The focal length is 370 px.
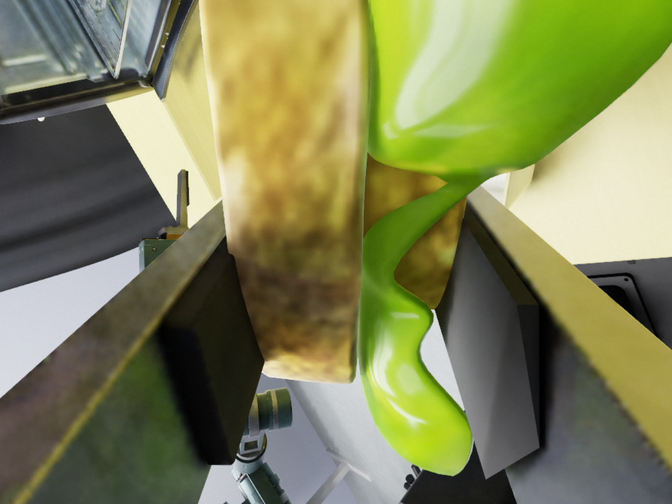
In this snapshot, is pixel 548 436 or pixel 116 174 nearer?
pixel 548 436

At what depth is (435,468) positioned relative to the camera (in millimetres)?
73

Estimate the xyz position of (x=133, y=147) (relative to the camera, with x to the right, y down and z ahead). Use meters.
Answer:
(-0.436, -0.226, 0.797)

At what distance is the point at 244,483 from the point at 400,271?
2.478ft

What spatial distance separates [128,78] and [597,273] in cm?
83.5

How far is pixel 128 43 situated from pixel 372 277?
545 millimetres

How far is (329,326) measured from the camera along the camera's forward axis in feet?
0.173

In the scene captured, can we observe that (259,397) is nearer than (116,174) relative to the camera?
Yes

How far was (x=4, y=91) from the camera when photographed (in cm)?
38.2

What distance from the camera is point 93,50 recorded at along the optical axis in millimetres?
431

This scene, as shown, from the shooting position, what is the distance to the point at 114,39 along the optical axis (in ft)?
1.460

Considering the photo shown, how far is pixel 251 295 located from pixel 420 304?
2.5 cm

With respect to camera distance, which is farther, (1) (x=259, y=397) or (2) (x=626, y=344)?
(1) (x=259, y=397)

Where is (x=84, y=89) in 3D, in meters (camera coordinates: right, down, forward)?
(-0.287, -0.185, 0.421)

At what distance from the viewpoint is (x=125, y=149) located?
1.107 meters

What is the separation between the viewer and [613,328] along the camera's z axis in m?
0.031

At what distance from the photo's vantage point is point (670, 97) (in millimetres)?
165

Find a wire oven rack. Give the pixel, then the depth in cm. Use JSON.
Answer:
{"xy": [123, 34], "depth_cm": 35.9}
